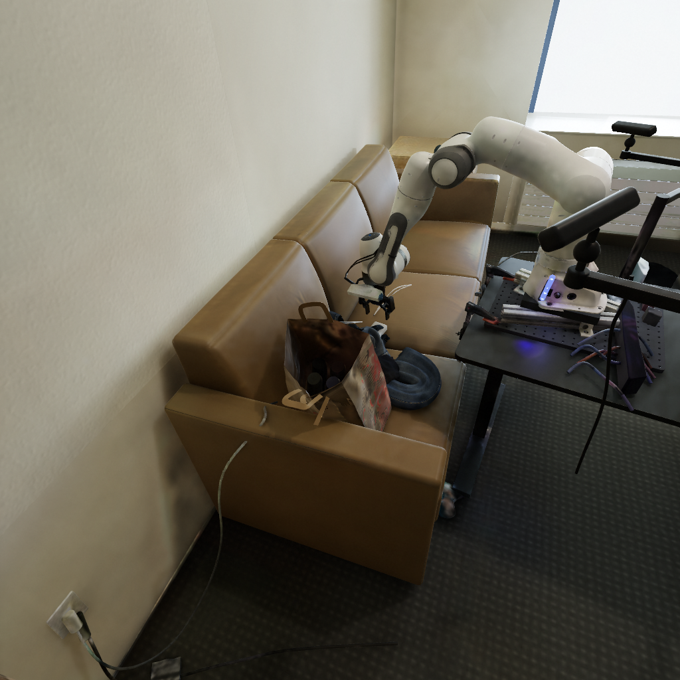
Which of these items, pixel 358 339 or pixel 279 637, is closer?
pixel 358 339

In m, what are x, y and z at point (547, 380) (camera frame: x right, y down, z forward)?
(0.538, 0.106, 1.065)

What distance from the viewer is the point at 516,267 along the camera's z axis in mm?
1475

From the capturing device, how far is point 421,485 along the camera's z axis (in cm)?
93.5

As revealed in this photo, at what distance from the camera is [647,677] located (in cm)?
116.3

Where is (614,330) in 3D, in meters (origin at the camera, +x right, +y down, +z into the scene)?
(0.750, -0.026, 1.121)

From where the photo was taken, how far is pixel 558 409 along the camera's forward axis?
1.889 metres

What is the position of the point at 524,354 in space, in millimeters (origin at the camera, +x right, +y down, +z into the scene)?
(512, 42, 1141)

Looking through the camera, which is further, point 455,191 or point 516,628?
point 455,191

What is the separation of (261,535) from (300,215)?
1.230m

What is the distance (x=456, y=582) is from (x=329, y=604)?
0.429m

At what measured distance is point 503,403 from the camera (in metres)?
1.931

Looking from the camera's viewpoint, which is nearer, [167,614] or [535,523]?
[167,614]

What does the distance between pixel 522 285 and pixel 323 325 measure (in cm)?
68.0

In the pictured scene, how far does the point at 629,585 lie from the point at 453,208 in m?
1.910

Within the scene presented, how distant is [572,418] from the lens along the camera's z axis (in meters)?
1.846

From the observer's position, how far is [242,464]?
1174mm

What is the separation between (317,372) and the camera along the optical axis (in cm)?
119.0

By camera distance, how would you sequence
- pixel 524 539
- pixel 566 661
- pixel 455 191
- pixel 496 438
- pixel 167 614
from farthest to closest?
pixel 455 191
pixel 496 438
pixel 524 539
pixel 167 614
pixel 566 661

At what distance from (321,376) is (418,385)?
398mm

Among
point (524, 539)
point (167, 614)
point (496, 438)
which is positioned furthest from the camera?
point (496, 438)

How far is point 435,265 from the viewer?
2.065 m

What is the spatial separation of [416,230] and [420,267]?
1.276 feet
